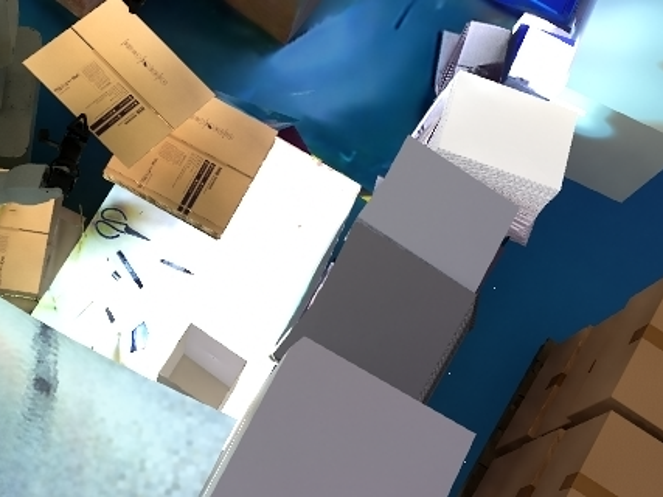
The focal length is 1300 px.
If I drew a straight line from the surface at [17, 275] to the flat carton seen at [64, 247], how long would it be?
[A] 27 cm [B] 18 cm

[B]

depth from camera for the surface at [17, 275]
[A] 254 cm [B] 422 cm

[B]

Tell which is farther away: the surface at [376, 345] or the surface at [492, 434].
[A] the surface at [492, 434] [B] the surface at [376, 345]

[A]

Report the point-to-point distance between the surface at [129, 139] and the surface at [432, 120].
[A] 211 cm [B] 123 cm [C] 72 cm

[B]

